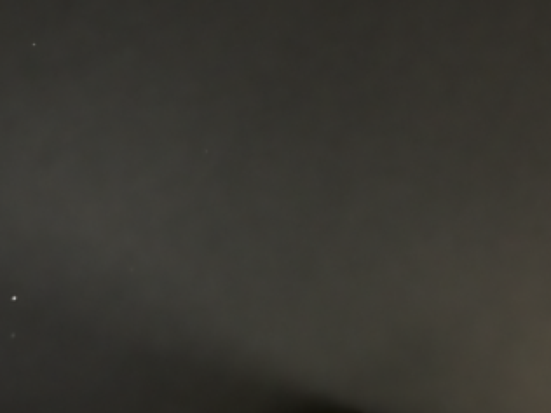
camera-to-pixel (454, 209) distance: 186 mm.
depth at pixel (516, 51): 186 mm.
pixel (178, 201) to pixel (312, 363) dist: 67 mm.
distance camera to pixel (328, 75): 191 mm.
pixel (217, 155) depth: 193 mm.
